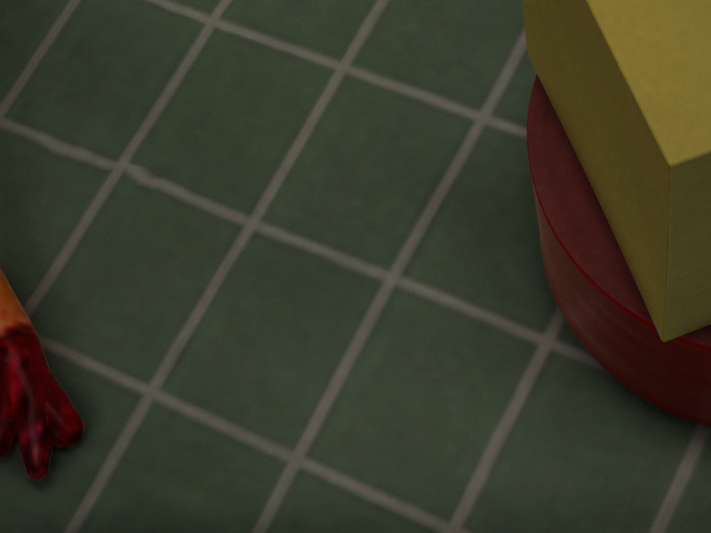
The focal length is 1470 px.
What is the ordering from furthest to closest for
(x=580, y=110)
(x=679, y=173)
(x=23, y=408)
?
(x=23, y=408) → (x=580, y=110) → (x=679, y=173)

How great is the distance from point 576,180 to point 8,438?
0.141 m

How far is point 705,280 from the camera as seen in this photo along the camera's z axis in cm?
25.8

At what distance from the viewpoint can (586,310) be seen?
0.997 ft

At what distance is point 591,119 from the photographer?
0.877 feet

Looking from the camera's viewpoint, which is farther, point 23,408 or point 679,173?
point 23,408

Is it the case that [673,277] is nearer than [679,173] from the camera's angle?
No

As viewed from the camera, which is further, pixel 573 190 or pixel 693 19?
pixel 573 190

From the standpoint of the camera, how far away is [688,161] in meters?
0.217

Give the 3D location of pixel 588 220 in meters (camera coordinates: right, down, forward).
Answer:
(0.046, -0.009, 0.291)

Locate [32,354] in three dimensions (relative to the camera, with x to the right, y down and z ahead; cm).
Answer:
(-7.4, 2.0, 33.8)

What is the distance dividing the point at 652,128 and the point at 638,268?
60 mm

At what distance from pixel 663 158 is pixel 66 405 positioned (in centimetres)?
16.8

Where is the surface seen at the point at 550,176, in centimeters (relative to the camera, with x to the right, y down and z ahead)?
(3.9, -1.8, 29.6)

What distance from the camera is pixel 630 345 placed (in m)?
0.297

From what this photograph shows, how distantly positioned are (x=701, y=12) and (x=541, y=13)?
5.3 centimetres

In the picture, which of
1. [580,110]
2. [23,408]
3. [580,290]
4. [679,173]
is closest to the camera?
[679,173]

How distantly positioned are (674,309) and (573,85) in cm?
4.5

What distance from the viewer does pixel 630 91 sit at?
22.3cm

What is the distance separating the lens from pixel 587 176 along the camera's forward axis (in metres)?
0.294

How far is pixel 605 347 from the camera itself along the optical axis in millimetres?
311

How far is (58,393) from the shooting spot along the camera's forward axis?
0.336m
